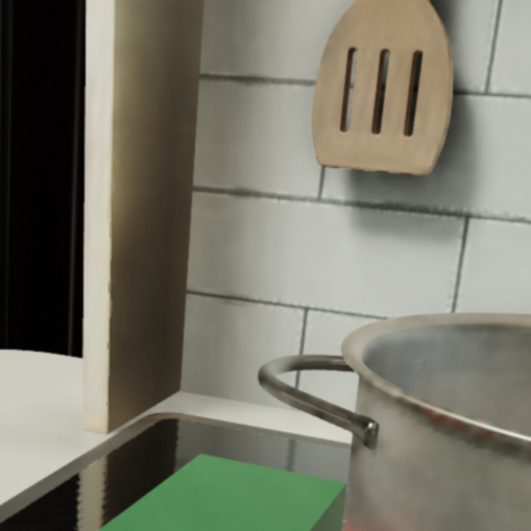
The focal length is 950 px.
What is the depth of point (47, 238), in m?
1.171
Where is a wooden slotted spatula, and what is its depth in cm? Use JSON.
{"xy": [407, 8], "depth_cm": 27.5}
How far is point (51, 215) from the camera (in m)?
1.167
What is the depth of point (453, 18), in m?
0.293
